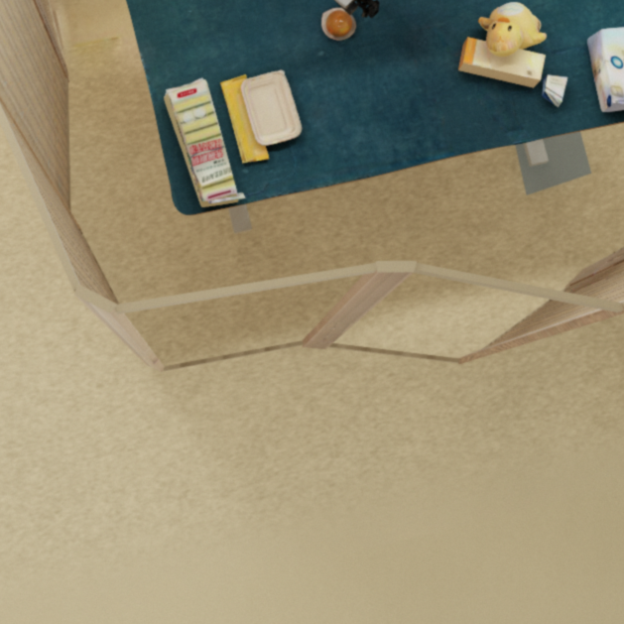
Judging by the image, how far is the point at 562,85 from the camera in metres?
3.12

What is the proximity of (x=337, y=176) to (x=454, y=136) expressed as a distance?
33.3 centimetres

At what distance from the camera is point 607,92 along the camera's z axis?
3.10 meters

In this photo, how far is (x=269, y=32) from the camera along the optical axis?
3.13 meters

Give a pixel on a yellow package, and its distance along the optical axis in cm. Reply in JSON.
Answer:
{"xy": [247, 138], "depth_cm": 307.5}

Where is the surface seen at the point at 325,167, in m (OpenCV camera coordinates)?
(0.037, -0.385, 3.099)

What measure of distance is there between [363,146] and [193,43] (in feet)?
1.75

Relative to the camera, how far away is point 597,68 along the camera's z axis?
10.312 feet

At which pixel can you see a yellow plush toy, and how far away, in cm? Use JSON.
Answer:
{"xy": [504, 39], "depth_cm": 302.0}

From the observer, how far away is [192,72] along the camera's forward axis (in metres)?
3.10

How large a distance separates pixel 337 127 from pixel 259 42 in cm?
31.4

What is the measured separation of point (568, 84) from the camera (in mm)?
3176

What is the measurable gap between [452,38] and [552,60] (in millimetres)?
275

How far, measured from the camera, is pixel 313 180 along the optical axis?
3.09 metres

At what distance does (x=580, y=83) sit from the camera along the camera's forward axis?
10.429 feet

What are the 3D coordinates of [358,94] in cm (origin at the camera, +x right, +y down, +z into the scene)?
(12.5, -58.3, 312.7)
